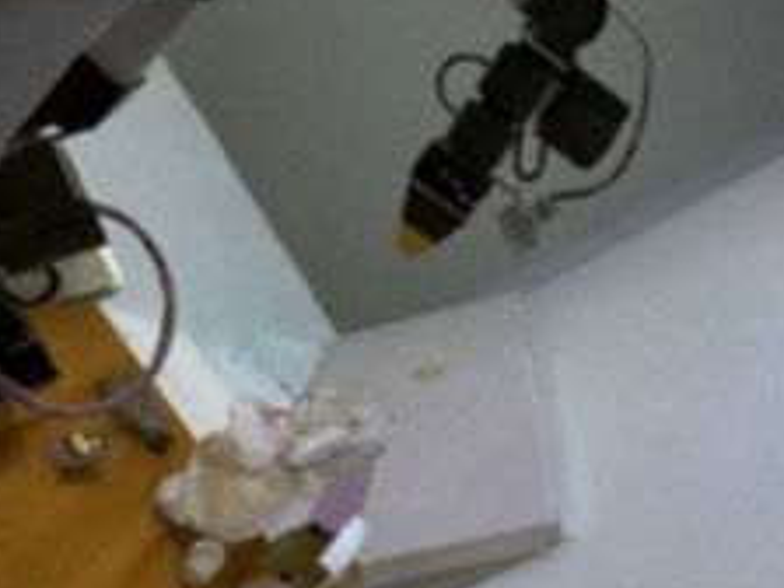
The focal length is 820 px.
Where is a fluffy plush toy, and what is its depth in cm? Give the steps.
Location: (250, 498)
Endpoints: (175, 521), (370, 381)
Span in the image = sqrt((370 - 175)^2 + (521 - 381)^2) = 240 px
Real span: about 21.6 cm
Distance from the camera = focal length * real span / span in the image = 820 * 21.6 / 240 = 73.8 cm
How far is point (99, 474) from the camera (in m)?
0.69
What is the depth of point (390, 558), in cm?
104.5
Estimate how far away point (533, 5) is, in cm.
67.0
